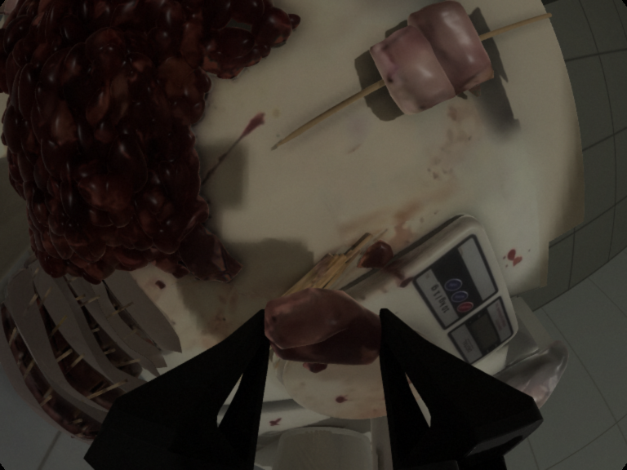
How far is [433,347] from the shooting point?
0.224 feet

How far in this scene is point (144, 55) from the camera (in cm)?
10.5

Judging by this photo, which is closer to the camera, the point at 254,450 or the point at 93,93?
the point at 254,450

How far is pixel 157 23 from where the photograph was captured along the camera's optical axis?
0.100 metres

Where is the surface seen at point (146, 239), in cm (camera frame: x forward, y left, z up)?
(17.4, 12.5, -0.3)

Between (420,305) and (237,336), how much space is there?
15.3 centimetres

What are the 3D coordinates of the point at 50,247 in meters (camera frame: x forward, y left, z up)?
(0.128, 0.194, -0.009)

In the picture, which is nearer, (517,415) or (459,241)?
(517,415)

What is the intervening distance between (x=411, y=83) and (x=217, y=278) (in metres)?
0.197

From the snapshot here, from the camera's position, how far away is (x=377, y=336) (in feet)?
0.334

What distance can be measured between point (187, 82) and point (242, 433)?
0.190 m

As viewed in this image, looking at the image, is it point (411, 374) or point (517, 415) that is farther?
point (411, 374)

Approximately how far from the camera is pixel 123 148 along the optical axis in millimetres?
125

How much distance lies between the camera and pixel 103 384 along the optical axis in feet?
0.582

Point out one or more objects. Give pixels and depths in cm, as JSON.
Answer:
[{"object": "loose bamboo skewers", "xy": [337, 257], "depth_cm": 19.9}, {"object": "meat skewer", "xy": [438, 55], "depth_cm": 11.2}]

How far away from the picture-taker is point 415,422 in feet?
0.248

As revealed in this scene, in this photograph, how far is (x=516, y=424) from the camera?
0.031 metres

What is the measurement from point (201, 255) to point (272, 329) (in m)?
0.130
